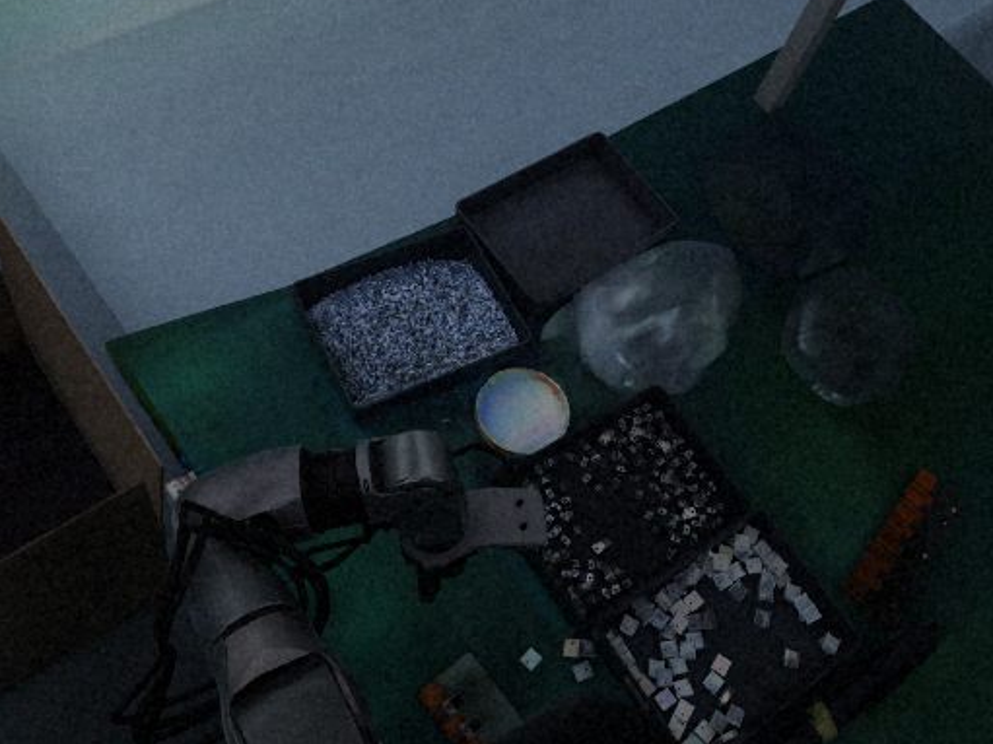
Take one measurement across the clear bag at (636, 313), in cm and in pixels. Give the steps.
Actual span ≈ 16.3 cm
Edges: (614, 268), (677, 394)
Span in pixels = sqrt((677 - 614)^2 + (394 - 268)^2) = 141 px
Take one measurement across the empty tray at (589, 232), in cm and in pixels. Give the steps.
Actual span ≈ 15.5 cm
Edges: (532, 163), (599, 275)
Span in pixels = sqrt((599 - 532)^2 + (275 - 163)^2) = 131 px
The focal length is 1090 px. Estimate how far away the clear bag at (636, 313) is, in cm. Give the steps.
Depth = focal length * actual span / span in pixels = 1090 * 16.3 / 141 = 126.0 cm
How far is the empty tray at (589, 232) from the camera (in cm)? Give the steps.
Depth = focal length * actual span / span in pixels = 1090 * 15.5 / 131 = 129.0 cm
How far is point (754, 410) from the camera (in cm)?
119.9
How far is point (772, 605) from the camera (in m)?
1.091
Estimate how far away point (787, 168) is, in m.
1.352
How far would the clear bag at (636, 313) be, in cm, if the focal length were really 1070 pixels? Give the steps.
Depth = focal length * actual span / span in pixels = 1070 * 16.3 / 141 = 123.7 cm
